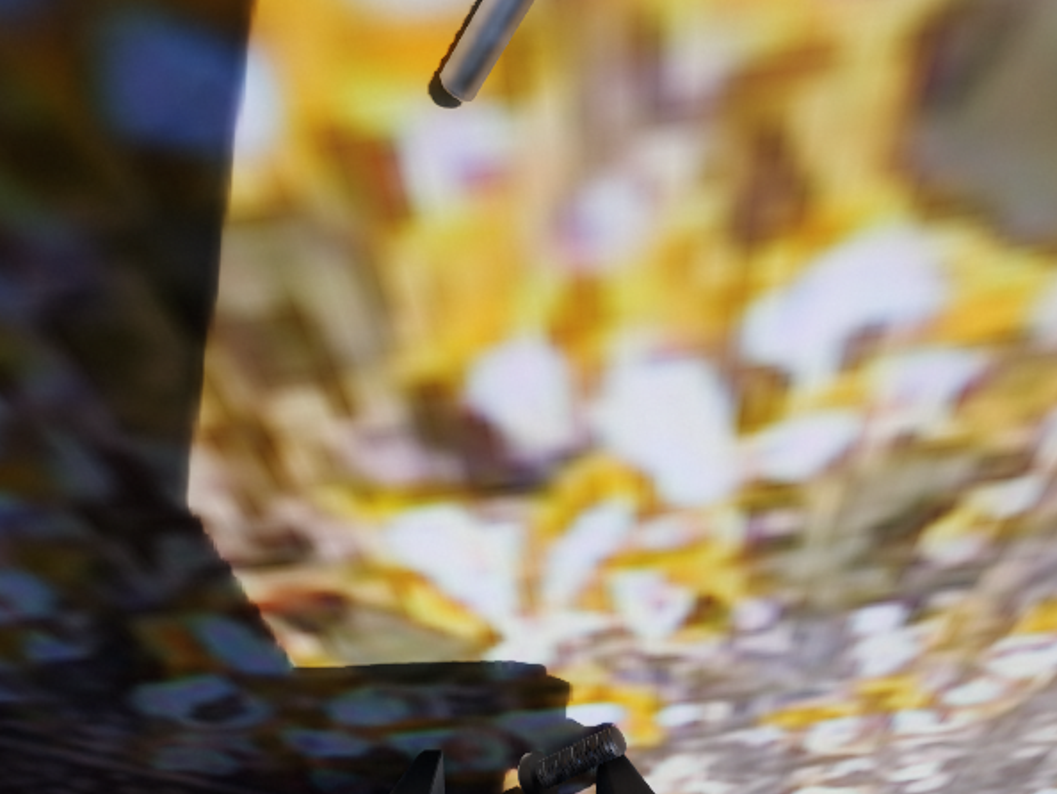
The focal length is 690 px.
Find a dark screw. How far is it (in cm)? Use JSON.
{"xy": [563, 764], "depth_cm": 9.5}
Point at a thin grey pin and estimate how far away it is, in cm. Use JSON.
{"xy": [508, 11], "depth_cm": 3.5}
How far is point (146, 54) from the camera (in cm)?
3.8
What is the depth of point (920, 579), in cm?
7.5
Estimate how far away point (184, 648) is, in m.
0.079
